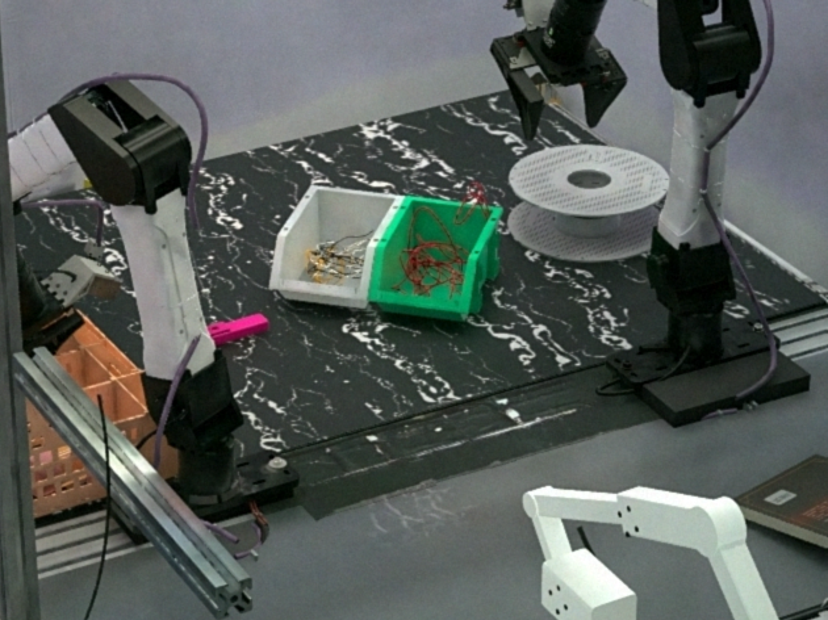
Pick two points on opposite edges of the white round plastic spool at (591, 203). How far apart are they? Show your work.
Physical size ≈ 15.7 cm
Edges: (523, 201), (651, 205)
Apparent size = √((651 - 523)² + (205 - 201)²) = 128 px
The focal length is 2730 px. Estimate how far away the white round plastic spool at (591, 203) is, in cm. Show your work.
Depth = focal length × physical size / apparent size = 2730 × 15.7 / 128 = 334.9 cm
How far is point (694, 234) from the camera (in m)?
3.025
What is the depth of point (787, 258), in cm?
344.0
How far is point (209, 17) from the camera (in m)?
3.548
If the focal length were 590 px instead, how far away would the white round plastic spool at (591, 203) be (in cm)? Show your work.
Depth = focal length × physical size / apparent size = 590 × 15.7 / 128 = 72.4 cm
